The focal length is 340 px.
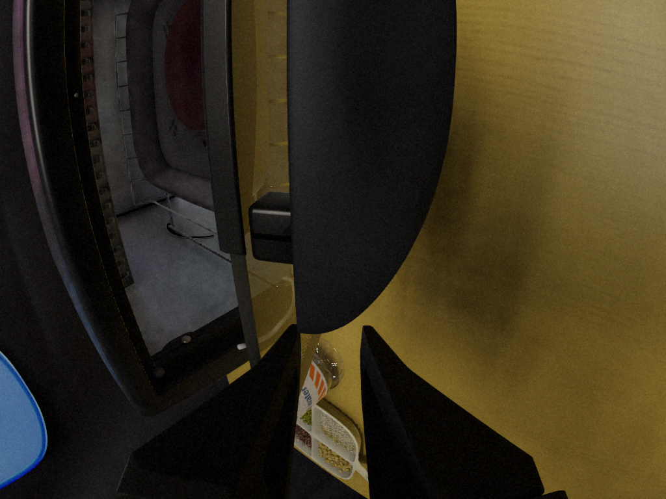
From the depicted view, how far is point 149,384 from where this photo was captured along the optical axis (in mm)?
133

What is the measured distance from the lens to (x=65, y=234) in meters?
0.090

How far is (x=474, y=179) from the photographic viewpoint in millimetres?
189

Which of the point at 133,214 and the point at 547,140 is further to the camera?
the point at 133,214

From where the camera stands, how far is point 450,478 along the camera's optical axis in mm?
40

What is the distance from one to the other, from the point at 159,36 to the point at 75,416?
1.871 ft

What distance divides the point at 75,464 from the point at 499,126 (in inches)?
29.35

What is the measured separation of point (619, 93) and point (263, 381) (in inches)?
7.75

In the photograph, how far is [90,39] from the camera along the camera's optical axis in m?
0.132

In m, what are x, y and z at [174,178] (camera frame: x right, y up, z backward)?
(-0.109, 0.049, -0.215)

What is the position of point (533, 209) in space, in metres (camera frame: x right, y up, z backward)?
(0.115, 0.023, -0.171)

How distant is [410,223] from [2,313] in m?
0.543

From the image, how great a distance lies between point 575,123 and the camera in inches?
5.44

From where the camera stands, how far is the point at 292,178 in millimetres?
60

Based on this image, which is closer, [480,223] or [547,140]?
[547,140]

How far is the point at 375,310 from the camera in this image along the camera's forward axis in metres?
0.283

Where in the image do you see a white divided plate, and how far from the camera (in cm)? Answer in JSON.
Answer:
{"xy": [334, 416], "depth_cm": 36.6}
